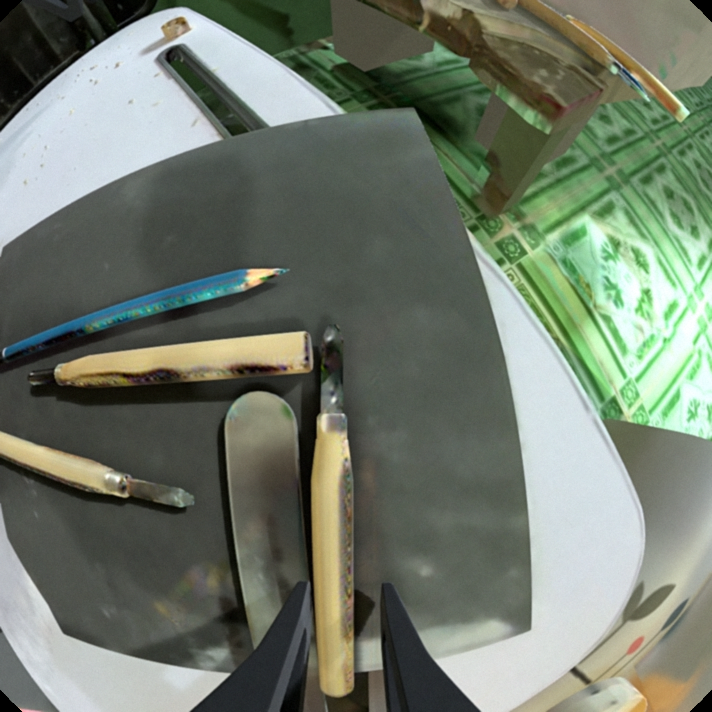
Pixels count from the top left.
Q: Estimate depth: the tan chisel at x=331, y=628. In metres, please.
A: roughly 0.082m
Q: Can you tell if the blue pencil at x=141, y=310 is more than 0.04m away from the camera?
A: yes
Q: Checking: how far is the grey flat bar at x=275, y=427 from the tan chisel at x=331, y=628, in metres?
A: roughly 0.069m
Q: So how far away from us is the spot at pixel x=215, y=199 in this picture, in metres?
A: roughly 0.120m
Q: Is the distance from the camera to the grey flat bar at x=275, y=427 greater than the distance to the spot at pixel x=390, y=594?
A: yes
